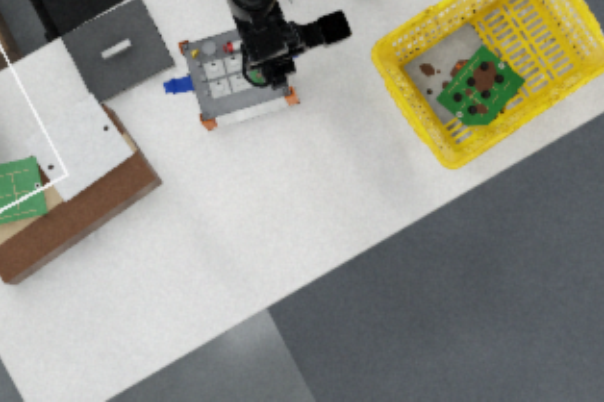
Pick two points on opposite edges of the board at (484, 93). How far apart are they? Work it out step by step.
Actual size ≈ 10.0 cm
Edges: (458, 71), (501, 108)
Size in the image = √((501 - 458)² + (108 - 71)²) = 57 px
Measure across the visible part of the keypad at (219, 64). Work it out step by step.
Actual size ≈ 13.4 cm
Edges: (211, 36), (233, 111)
Size in the image = √((233 - 211)² + (111 - 36)²) = 78 px
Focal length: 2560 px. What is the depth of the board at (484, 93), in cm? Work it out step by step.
Depth = focal length × actual size / size in the image = 2560 × 10.0 / 57 = 449.1 cm
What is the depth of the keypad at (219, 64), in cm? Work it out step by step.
Depth = focal length × actual size / size in the image = 2560 × 13.4 / 78 = 439.8 cm
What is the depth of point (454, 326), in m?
5.132
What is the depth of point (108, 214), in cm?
439.7
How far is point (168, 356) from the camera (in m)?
4.453
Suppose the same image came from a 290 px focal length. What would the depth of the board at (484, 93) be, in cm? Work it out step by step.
Depth = focal length × actual size / size in the image = 290 × 10.0 / 57 = 50.9 cm
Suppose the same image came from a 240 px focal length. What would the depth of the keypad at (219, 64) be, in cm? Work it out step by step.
Depth = focal length × actual size / size in the image = 240 × 13.4 / 78 = 41.2 cm
